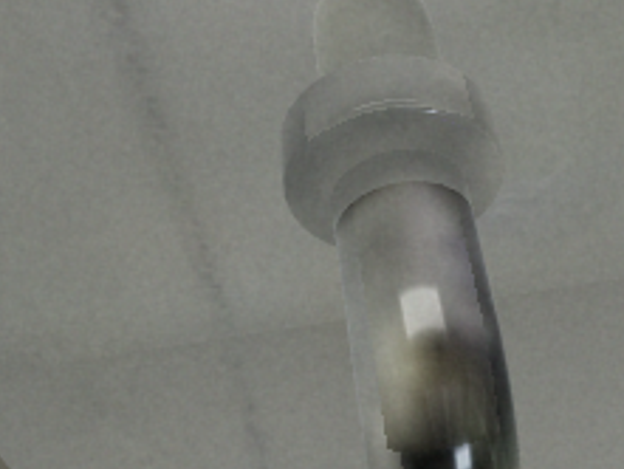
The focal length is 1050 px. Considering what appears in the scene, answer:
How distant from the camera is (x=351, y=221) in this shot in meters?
0.150

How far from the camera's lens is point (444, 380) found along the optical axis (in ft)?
0.431

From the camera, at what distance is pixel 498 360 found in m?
0.136

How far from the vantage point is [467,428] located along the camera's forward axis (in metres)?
0.131

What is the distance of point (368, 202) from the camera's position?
14.9cm

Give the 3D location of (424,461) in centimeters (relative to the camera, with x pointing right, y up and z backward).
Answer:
(1.5, -2.9, -13.2)

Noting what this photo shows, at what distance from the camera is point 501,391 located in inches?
5.31

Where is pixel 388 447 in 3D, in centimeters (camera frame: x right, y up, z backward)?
(1.0, -2.8, -13.4)

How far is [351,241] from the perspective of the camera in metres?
0.148

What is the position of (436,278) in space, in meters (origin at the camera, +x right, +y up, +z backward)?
(0.017, -0.006, -0.138)

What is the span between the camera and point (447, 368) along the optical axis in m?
0.132

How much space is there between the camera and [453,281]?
0.453ft
